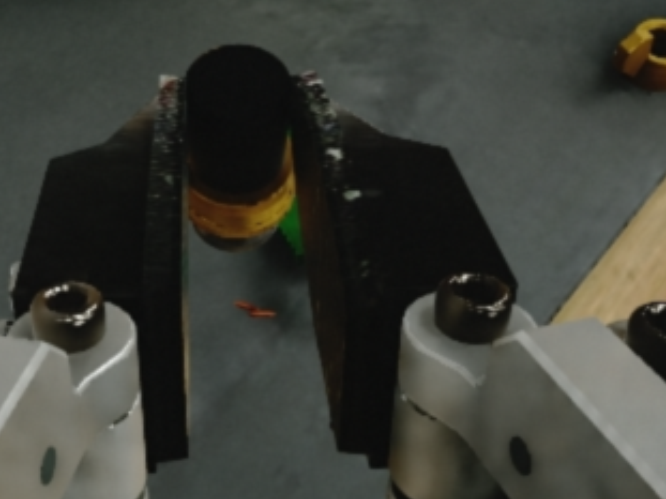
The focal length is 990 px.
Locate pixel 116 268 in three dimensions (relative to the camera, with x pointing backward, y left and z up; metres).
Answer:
(-0.083, 0.018, -0.002)

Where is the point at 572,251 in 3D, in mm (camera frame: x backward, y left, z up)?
(-310, -71, 0)

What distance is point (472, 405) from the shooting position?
2.82 inches

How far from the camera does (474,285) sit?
76mm

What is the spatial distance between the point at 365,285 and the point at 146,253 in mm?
18

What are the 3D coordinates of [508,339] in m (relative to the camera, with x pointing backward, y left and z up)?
(-0.065, -0.011, -0.006)

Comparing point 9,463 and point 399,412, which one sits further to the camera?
point 399,412

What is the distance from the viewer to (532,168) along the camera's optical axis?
323 millimetres

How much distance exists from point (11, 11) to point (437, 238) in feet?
0.94

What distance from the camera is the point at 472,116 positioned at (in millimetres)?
330

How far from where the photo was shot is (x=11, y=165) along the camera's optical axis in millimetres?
307

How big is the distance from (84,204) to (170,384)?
2.0cm

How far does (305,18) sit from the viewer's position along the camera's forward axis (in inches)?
13.58

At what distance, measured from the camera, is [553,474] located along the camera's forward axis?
0.06 metres

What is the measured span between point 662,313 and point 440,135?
0.26 metres

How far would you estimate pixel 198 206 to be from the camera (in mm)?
143

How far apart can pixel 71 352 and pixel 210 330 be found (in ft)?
0.71

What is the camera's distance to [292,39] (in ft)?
1.11
